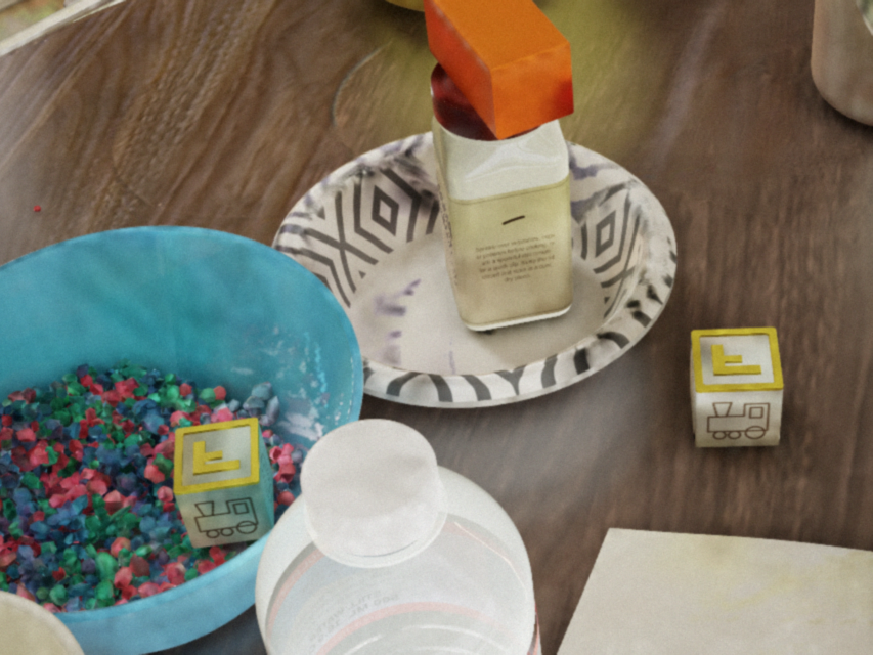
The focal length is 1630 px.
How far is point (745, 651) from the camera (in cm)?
49.9
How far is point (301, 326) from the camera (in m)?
0.581
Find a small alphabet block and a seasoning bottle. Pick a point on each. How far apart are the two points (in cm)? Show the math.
Small alphabet block: at (726, 382), depth: about 56.1 cm
Seasoning bottle: at (504, 253), depth: about 60.0 cm
Difference across the image: about 8.6 cm
Depth difference = 60.0 - 56.1 = 3.9 cm
Straight-line distance = sqrt(difference across the image^2 + depth difference^2) = sqrt(8.6^2 + 3.9^2) = 9.4 cm
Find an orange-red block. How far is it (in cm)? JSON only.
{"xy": [510, 36], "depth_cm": 53.4}
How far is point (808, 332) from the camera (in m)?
0.612
